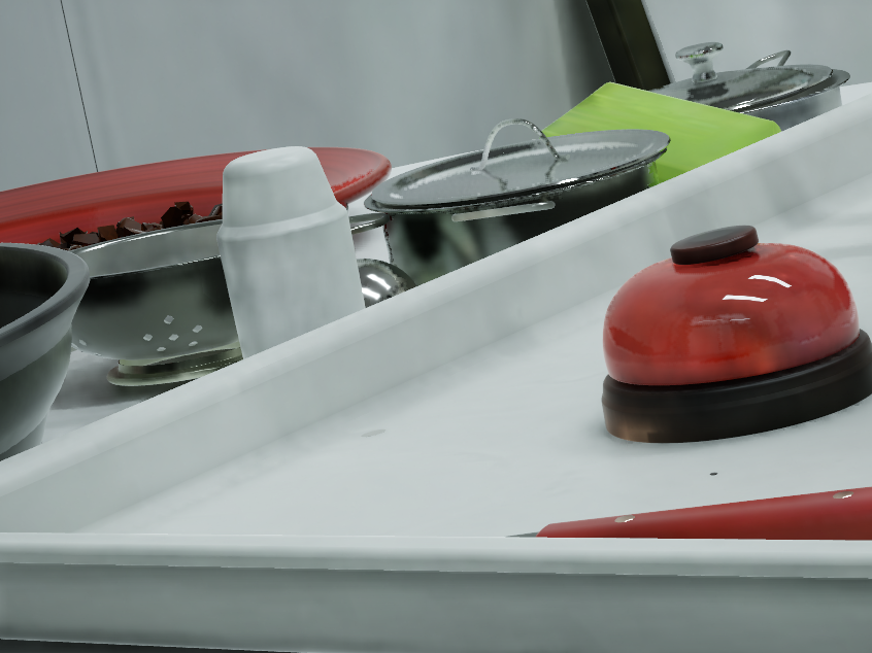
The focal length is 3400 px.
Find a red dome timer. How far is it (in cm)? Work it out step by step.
Location: (713, 350)
Edge pixels: (604, 357), (856, 307)
Size in the image = sqrt((856 - 604)^2 + (357 - 307)^2) = 257 px
Physical size: about 6.5 cm
Distance from the camera = focal length * physical size / size in the image = 3400 * 6.5 / 257 = 86.0 cm
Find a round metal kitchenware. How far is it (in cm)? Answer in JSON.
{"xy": [749, 82], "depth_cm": 125.7}
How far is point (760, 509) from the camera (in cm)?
73.0
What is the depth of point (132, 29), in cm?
186.4
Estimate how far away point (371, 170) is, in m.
1.278
